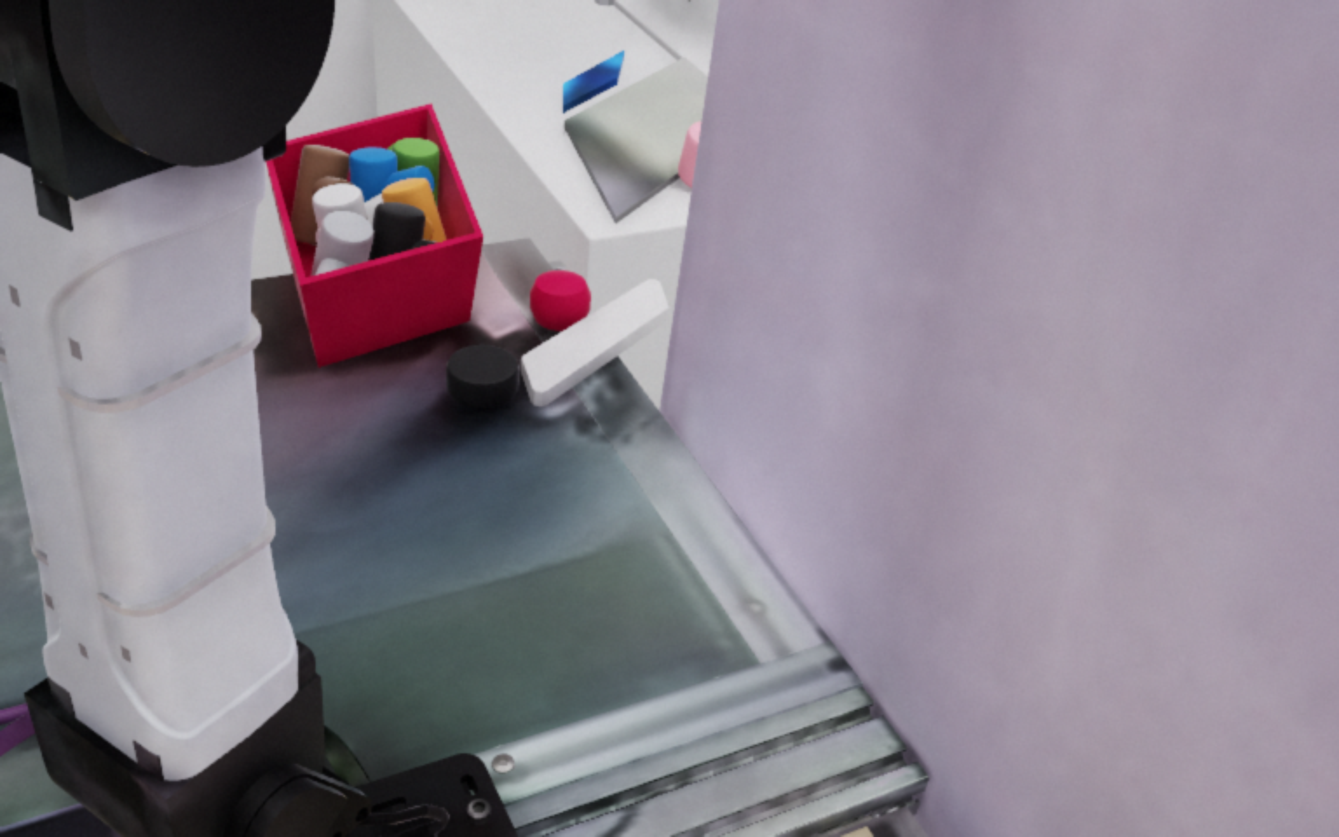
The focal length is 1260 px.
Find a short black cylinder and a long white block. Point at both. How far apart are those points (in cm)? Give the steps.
Short black cylinder: at (492, 368), depth ≈ 79.2 cm
Long white block: at (574, 342), depth ≈ 83.8 cm
Difference across the image ≈ 5.2 cm
Depth difference = 83.8 - 79.2 = 4.6 cm
Straight-line distance = √(difference across the image² + depth difference²) = √(5.2² + 4.6²) = 6.9 cm
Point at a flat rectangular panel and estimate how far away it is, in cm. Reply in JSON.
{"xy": [630, 170], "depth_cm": 110.1}
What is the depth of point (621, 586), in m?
0.680
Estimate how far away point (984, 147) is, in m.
0.491
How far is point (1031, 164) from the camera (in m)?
0.469
